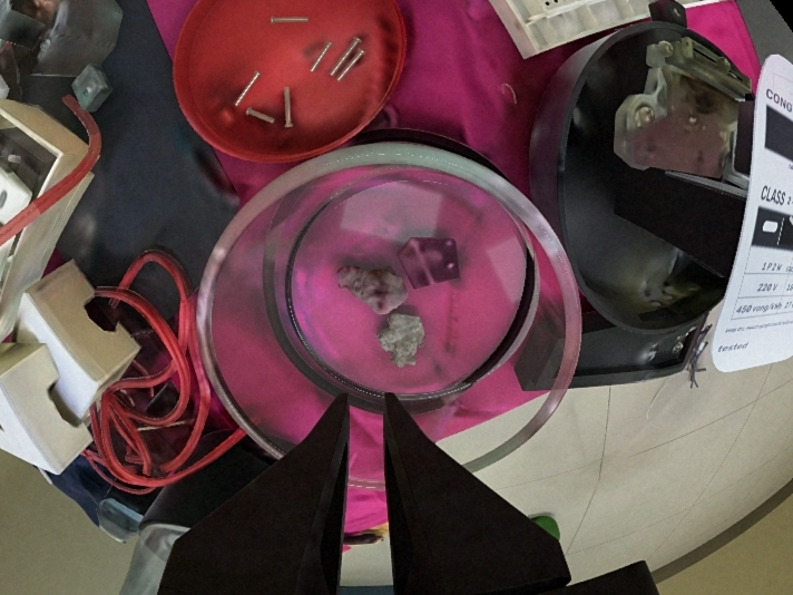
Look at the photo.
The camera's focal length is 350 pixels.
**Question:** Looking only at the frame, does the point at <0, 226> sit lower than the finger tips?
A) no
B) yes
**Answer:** A

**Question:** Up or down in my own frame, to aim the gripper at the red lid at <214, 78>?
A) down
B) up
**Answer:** B

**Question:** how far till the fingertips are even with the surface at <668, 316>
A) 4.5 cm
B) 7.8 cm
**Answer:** A

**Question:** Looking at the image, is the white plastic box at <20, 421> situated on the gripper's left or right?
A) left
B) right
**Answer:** A

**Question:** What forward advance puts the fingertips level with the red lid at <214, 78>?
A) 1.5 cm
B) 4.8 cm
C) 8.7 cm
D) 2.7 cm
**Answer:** C

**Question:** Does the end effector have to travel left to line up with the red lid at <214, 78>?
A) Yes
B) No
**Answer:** A

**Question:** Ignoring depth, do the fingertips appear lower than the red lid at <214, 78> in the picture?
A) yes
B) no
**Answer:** A

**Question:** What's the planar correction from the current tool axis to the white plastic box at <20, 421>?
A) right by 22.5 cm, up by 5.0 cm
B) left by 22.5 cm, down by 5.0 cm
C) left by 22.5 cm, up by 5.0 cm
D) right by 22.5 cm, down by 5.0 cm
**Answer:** B

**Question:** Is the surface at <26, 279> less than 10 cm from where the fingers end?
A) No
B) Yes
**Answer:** A

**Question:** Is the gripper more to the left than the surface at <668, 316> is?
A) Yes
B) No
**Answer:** A

